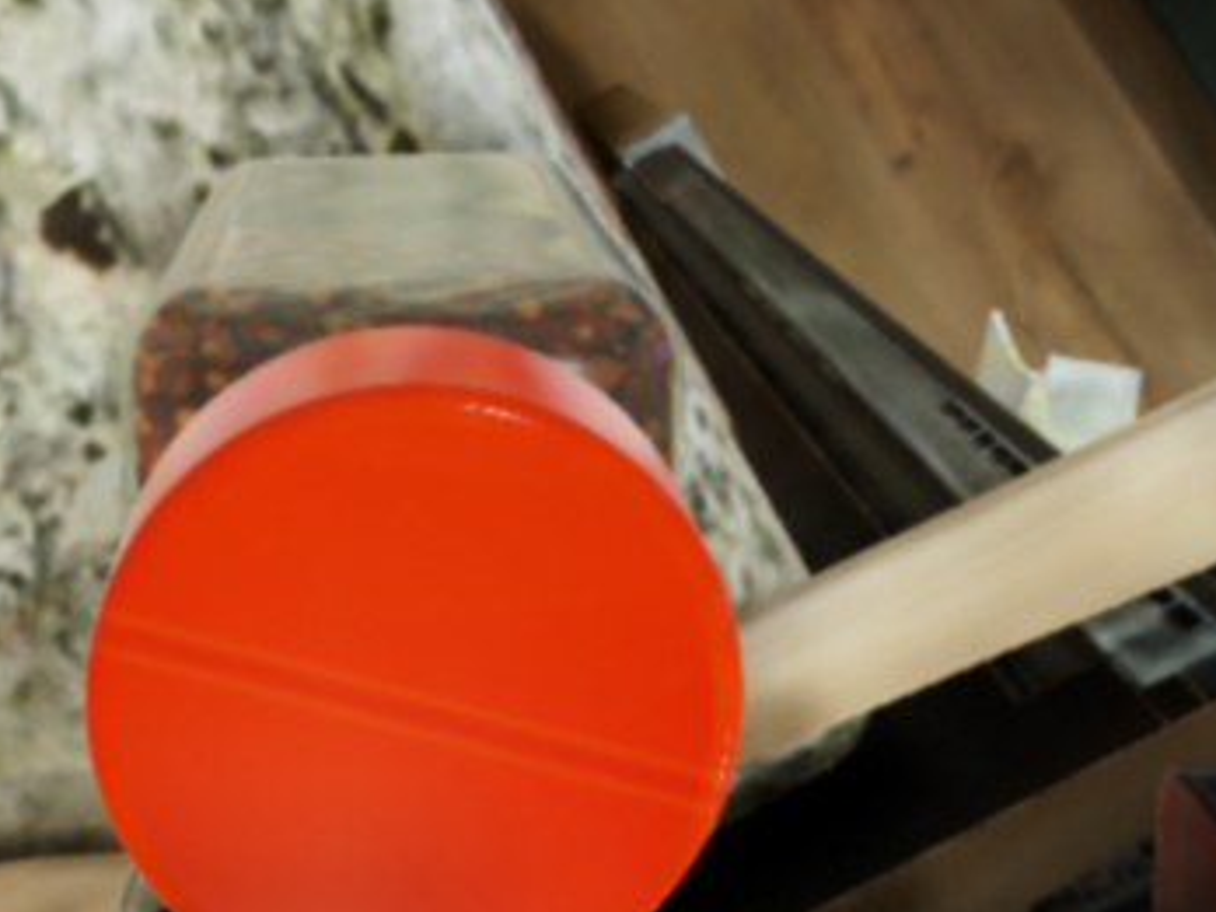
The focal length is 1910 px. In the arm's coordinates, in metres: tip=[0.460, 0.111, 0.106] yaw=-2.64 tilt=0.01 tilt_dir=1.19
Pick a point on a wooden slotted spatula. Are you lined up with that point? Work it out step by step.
Wooden slotted spatula: pixel (1050, 553)
Where the gripper would land: (463, 704)
Gap right in the picture: about 0.100 m
Gap up in the picture: about -0.036 m (measured parallel to the ground, though from here the point appears above the landing spot)
Picture right, in the arm's axes = (cos(yaw), sin(yaw)) = (cos(-2.64), sin(-2.64)) = (-0.877, -0.481)
Picture up, in the arm's axes = (-sin(yaw), cos(yaw)) = (0.481, -0.877)
Move = gap right * picture right + gap up * picture up = 0.100 * (-0.877, -0.481) + (-0.036) * (0.481, -0.877) = (-0.105, -0.017) m
Target = tip + move = (0.460, 0.111) + (-0.105, -0.017) = (0.355, 0.094) m
Distance to move = sqrt((-0.105)^2 + (-0.017)^2) = 0.106 m
Lined up (within 0.02 m)? 0.106 >= 0.02, so no
